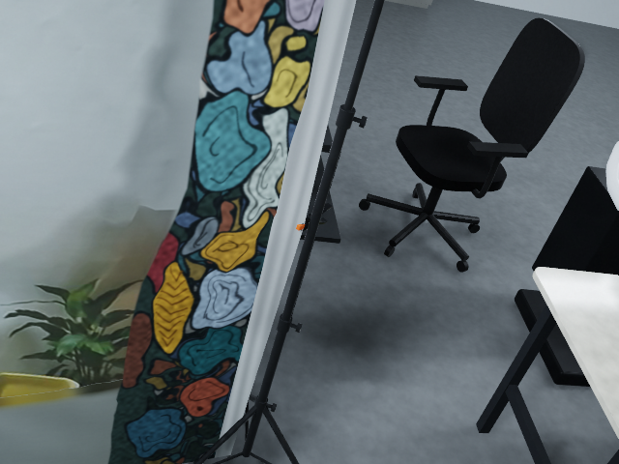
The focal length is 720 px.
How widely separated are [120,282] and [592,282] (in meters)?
1.526

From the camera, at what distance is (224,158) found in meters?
1.410

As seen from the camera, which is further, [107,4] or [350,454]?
[350,454]

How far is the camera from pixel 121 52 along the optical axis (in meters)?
1.204

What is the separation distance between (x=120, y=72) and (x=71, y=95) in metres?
0.093

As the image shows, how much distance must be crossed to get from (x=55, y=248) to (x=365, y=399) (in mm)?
1566

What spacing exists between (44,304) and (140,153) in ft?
1.363

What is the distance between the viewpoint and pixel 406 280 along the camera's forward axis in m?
3.301

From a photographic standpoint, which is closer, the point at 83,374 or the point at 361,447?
the point at 83,374

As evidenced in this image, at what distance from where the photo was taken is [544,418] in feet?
9.246

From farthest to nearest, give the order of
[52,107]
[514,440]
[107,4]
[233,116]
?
[514,440], [233,116], [52,107], [107,4]

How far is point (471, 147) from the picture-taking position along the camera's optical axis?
2.984 meters

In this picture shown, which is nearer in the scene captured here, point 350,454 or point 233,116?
point 233,116

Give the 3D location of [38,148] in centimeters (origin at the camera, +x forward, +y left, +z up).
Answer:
(127.2, 48.1, 14.8)

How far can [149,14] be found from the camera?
1.174m

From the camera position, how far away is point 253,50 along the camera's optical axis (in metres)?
1.281

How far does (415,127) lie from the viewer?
347.4 cm

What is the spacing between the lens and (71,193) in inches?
53.20

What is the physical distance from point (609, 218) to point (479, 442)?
964 mm

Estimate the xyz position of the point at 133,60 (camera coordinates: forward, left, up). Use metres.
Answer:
(1.218, 0.298, 0.292)

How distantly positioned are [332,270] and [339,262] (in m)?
0.075

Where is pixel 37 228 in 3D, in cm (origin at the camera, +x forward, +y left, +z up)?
(137.7, 52.3, 0.7)

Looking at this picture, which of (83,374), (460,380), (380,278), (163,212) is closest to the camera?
(163,212)
